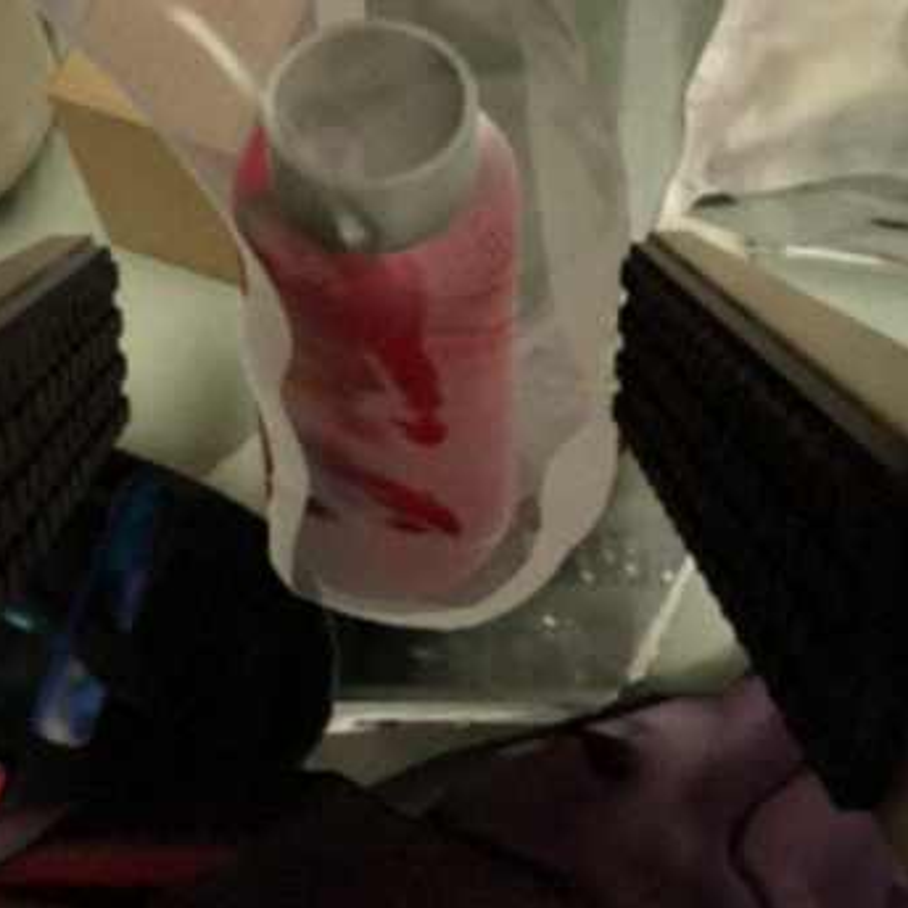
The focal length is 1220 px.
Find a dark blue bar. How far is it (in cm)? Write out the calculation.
Position in the image: (128, 534)
Edges: (55, 741), (155, 483)
Size in the image = √((155 - 55)² + (741 - 483)²) = 277 px
True size ≈ 5.0 cm
Depth = focal length × true size / size in the image = 1220 × 5.0 / 277 = 22.0 cm
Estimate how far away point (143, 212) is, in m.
0.281
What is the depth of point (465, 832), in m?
0.222
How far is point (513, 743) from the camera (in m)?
0.243
